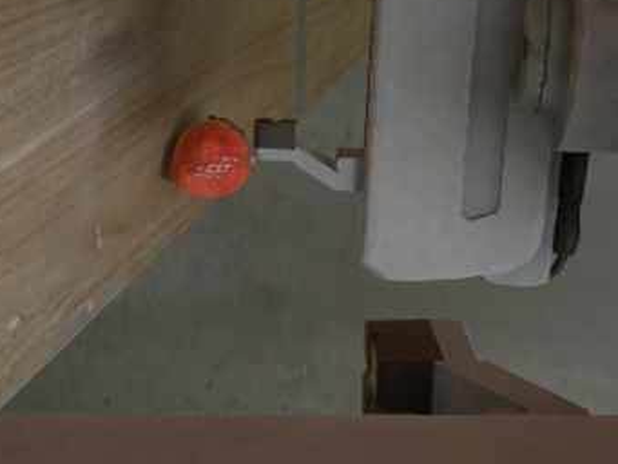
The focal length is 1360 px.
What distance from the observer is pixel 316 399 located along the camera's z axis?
1.31 metres

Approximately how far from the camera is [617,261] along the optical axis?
1.17m

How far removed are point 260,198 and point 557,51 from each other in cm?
73.3

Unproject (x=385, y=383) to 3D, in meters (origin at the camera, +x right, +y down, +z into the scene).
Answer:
(0.011, 0.022, 0.196)

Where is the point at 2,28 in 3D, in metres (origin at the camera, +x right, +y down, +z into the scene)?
(-0.124, -0.083, 0.544)

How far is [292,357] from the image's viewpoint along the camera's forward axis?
130.1cm

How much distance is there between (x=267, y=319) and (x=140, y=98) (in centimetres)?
62.6

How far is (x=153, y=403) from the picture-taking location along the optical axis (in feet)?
4.49

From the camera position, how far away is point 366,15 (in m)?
1.09

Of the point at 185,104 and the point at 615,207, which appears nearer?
the point at 185,104

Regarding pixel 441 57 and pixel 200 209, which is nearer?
pixel 441 57

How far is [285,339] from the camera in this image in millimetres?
1295

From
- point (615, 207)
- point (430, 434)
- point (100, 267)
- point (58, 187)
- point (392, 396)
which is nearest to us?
point (430, 434)

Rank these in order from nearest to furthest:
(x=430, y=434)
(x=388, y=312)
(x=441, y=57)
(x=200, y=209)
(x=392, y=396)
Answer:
(x=430, y=434) → (x=392, y=396) → (x=441, y=57) → (x=200, y=209) → (x=388, y=312)

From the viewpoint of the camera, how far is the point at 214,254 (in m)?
1.28

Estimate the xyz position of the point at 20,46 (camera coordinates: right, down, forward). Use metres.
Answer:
(-0.120, -0.077, 0.561)

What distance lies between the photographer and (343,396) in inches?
51.18

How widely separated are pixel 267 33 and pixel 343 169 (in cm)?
31.9

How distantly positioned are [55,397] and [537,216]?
934 millimetres

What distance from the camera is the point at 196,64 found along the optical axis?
754 millimetres

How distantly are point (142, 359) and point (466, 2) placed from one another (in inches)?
34.47

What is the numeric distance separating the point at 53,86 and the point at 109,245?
11.0cm

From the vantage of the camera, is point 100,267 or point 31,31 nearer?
point 31,31
